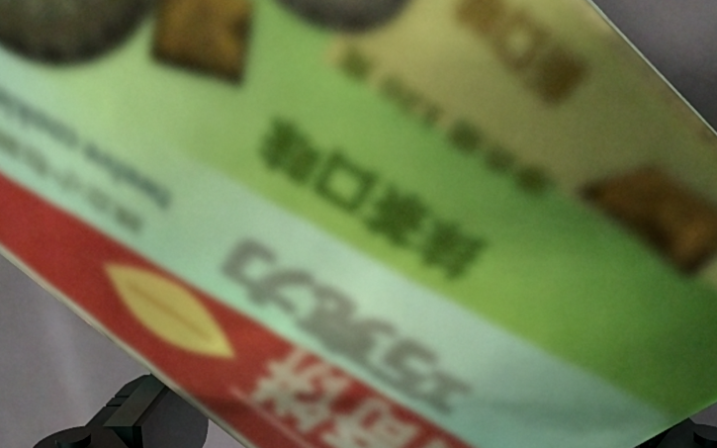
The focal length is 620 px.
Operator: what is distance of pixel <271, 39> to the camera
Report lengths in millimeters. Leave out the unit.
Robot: 87
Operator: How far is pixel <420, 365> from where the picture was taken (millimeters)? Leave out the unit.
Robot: 102
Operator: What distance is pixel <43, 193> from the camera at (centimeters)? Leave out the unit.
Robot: 10.8
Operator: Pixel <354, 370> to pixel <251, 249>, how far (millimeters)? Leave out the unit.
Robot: 27
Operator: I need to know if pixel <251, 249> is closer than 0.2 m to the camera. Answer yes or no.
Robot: yes
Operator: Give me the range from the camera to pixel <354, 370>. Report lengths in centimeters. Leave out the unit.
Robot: 10.6
